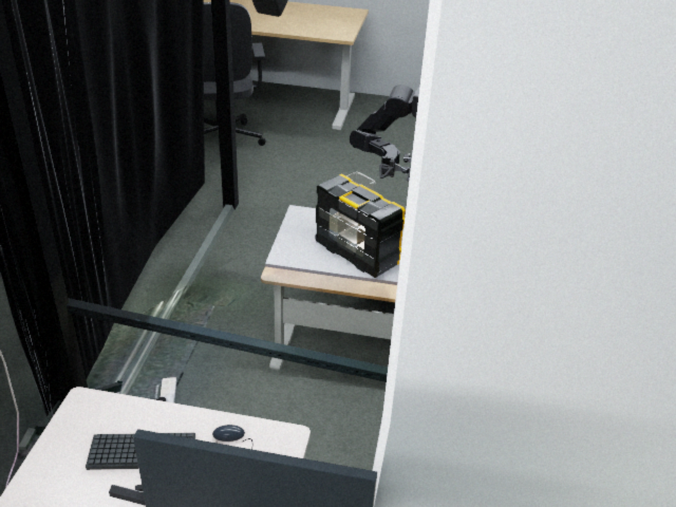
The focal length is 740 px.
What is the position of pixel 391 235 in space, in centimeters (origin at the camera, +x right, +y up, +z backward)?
(22.6, 7.8, -311.9)

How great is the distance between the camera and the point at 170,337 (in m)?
3.769

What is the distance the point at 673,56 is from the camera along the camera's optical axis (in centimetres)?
121.4

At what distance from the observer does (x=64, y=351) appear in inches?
108.87

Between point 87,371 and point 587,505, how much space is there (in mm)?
2305

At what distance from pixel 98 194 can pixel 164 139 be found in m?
0.865

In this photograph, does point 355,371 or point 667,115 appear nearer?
point 667,115

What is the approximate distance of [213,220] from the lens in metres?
4.657

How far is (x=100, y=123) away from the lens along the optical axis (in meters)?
3.157

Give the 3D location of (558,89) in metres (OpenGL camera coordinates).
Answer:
(0.379, 0.283, -1.270)

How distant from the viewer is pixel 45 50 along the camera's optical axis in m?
2.612

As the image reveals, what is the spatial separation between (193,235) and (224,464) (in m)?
2.798

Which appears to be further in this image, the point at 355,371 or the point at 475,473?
the point at 355,371

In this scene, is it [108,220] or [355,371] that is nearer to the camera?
[355,371]

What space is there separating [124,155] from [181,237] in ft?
3.418

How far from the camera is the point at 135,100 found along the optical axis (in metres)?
3.512

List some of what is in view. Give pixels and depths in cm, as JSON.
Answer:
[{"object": "mouse", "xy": [229, 432], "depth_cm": 233.0}]

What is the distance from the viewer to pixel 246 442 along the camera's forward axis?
233.9cm
